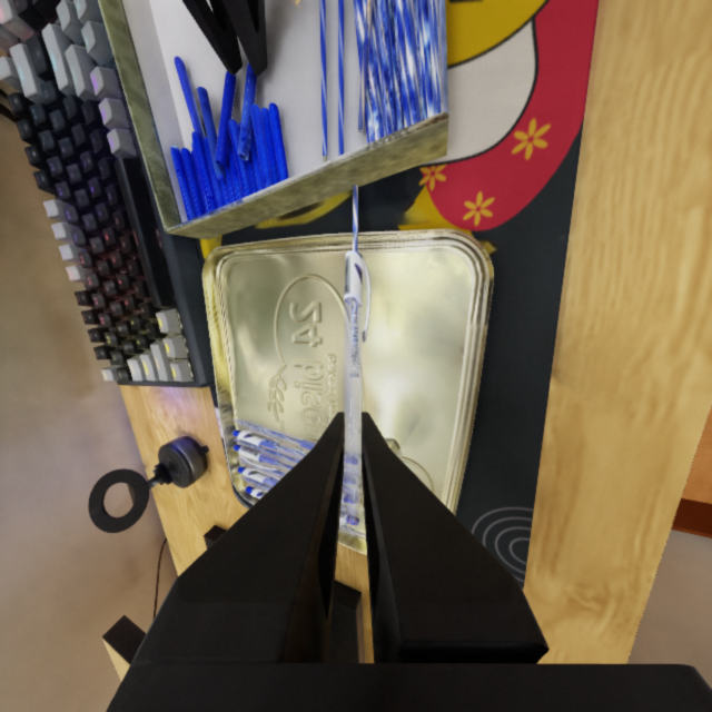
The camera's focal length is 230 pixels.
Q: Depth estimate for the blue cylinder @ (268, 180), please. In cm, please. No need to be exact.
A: around 16 cm
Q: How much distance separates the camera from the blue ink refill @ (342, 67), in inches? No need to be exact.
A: around 5 in
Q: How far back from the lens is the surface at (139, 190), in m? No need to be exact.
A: around 0.19 m
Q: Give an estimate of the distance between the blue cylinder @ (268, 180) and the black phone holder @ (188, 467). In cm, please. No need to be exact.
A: around 30 cm
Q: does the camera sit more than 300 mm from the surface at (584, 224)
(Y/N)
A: N
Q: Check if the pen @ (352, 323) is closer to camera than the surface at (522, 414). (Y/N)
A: Y
